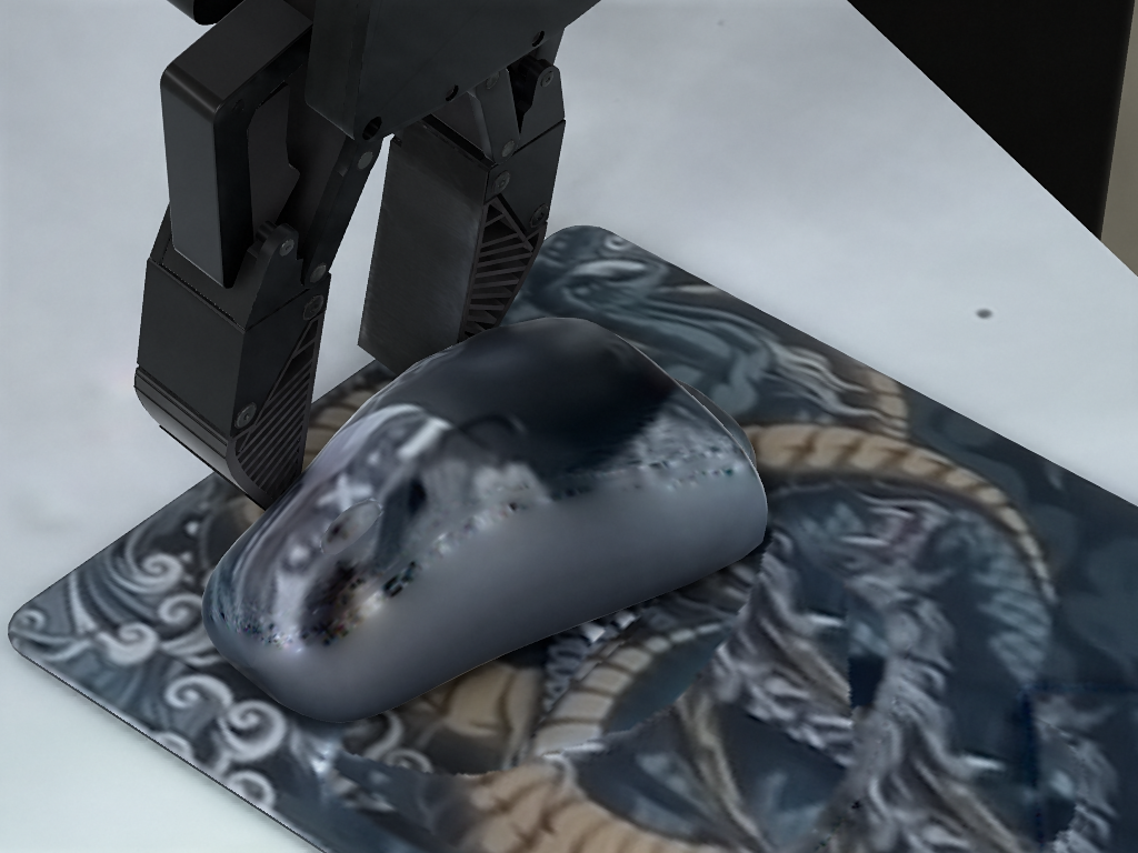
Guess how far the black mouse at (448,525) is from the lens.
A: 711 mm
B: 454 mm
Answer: A: 711 mm
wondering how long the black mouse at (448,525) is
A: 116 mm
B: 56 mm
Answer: A: 116 mm
